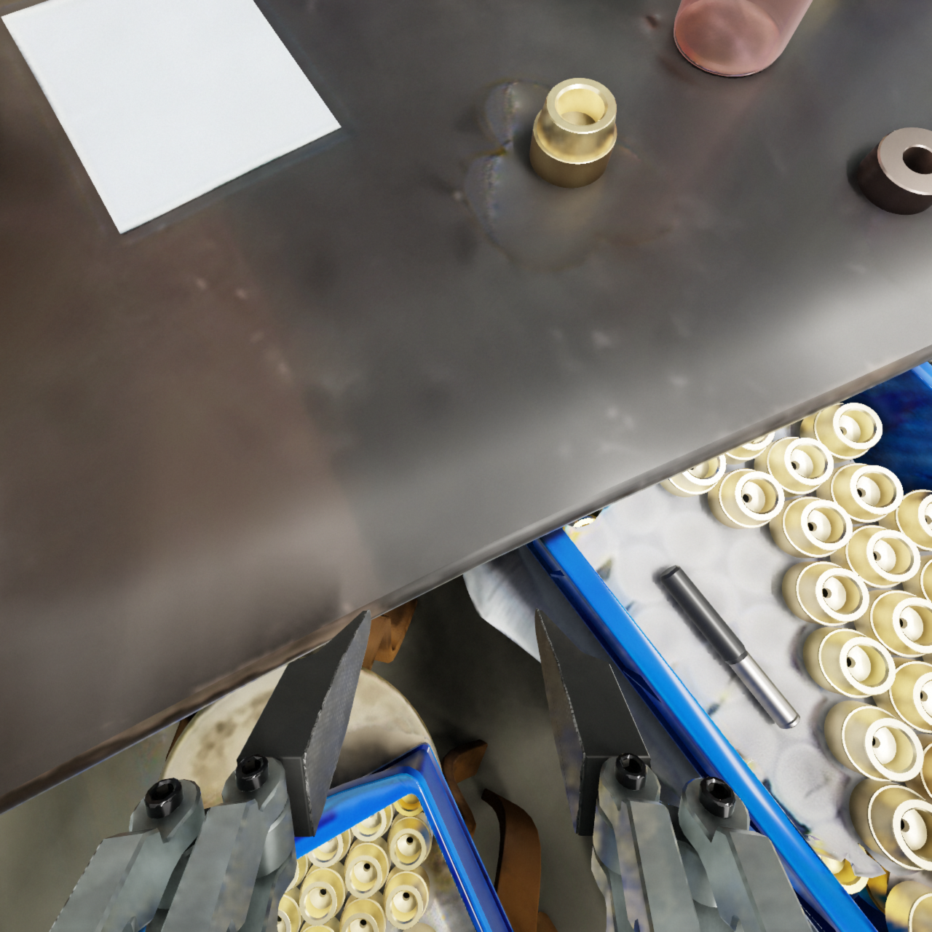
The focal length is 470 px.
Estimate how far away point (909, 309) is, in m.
0.217
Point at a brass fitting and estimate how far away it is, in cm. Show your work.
Position in the image: (566, 116)
Edge pixels: (535, 119), (613, 145)
Apparent size = sqrt((613 - 535)^2 + (145 - 119)^2) = 82 px
Actual size ≈ 4.0 cm
Depth = focal length * actual size / apparent size = 470 * 4.0 / 82 = 22.9 cm
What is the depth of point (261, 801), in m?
0.077
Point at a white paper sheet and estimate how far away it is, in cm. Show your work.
Position in the image: (151, 92)
Edge pixels: (64, 130), (266, 19)
Apparent size = sqrt((266 - 64)^2 + (130 - 19)^2) = 230 px
Actual size ≈ 12.4 cm
Depth = focal length * actual size / apparent size = 470 * 12.4 / 230 = 25.3 cm
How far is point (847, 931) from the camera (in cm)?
20.8
